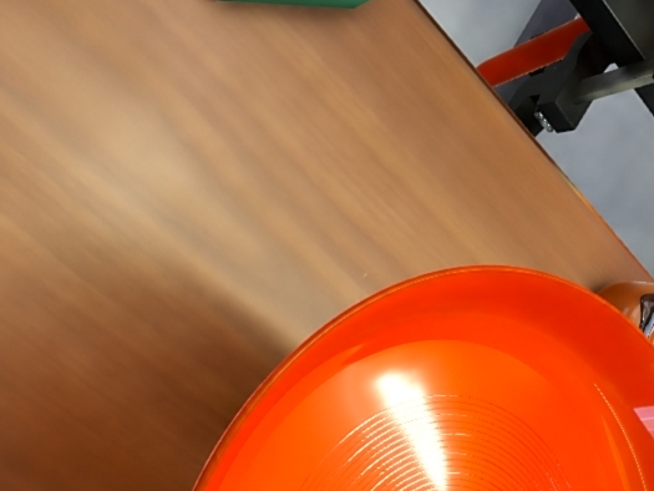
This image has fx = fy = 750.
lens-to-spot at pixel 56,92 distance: 9.4 in
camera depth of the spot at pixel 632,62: 17.0 in
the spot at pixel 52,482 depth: 9.1 in
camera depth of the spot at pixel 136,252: 9.9 in
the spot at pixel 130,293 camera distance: 9.8 in
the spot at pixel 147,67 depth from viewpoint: 10.1 in
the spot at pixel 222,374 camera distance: 10.5 in
